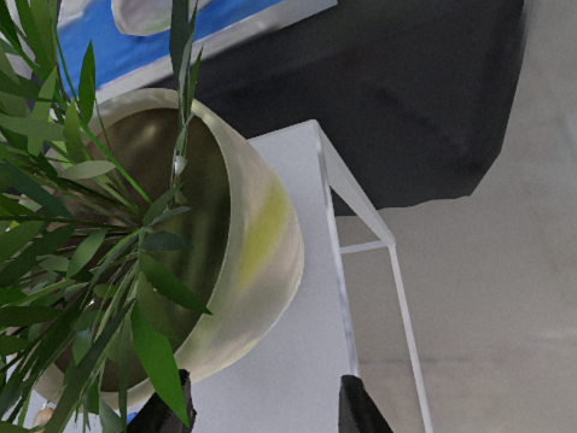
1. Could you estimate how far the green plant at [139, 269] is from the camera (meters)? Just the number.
0.086
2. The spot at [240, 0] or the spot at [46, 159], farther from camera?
spot at [240, 0]
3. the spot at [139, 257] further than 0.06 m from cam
Yes.
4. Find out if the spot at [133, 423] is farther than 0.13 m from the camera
No.
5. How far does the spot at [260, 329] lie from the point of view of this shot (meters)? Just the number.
0.197
